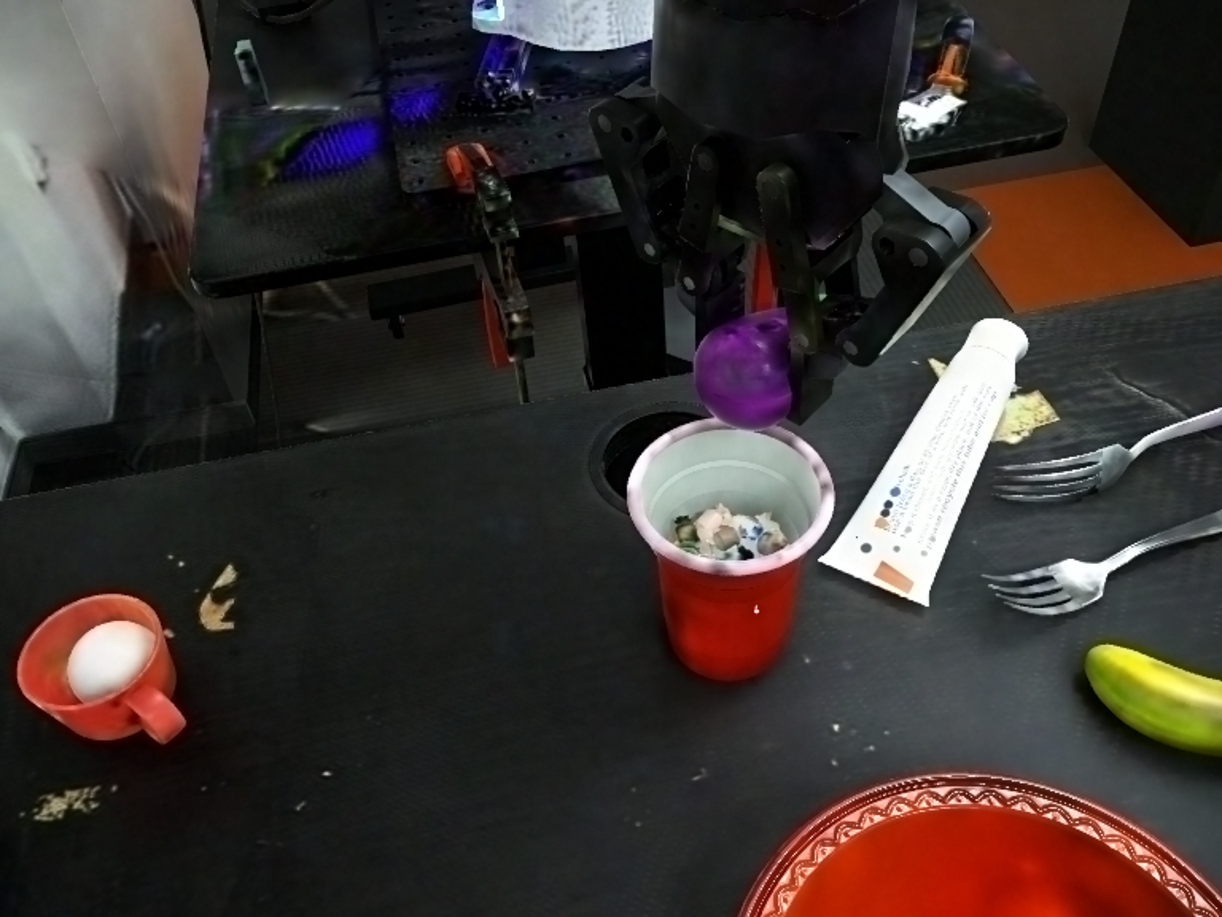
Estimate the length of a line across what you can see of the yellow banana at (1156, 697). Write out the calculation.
Actual size ≈ 3.0 cm
Edge pixels: (1144, 735), (1168, 664)
Size in pixels = sqrt((1168 - 1144)^2 + (735 - 664)^2) = 75 px
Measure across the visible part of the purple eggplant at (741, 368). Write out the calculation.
Actual size ≈ 4.1 cm
Edge pixels: (740, 317), (744, 431)
Size in pixels = sqrt((744 - 740)^2 + (431 - 317)^2) = 114 px
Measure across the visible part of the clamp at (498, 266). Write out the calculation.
Actual size ≈ 18.2 cm
Edge pixels: (471, 143), (529, 399)
Size in pixels = sqrt((529 - 471)^2 + (399 - 143)^2) = 262 px
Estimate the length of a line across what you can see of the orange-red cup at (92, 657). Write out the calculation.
Actual size ≈ 6.3 cm
Edge pixels: (81, 598), (109, 740)
Size in pixels = sqrt((109 - 81)^2 + (740 - 598)^2) = 145 px
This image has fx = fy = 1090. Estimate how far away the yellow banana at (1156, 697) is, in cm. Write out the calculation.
Depth = focal length * actual size / size in pixels = 1090 * 3.0 / 75 = 43.6 cm
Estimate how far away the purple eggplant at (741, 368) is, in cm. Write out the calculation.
Depth = focal length * actual size / size in pixels = 1090 * 4.1 / 114 = 39.2 cm
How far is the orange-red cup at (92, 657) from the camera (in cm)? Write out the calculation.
Depth = focal length * actual size / size in pixels = 1090 * 6.3 / 145 = 47.4 cm
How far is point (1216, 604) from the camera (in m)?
0.492
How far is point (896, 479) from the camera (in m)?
0.528
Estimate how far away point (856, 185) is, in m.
0.310
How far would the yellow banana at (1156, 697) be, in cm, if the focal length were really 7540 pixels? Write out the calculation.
Depth = focal length * actual size / size in pixels = 7540 * 3.0 / 75 = 301.6 cm
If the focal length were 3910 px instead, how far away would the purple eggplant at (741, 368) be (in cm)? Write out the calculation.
Depth = focal length * actual size / size in pixels = 3910 * 4.1 / 114 = 140.6 cm
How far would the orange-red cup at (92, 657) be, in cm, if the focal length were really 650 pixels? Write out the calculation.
Depth = focal length * actual size / size in pixels = 650 * 6.3 / 145 = 28.2 cm
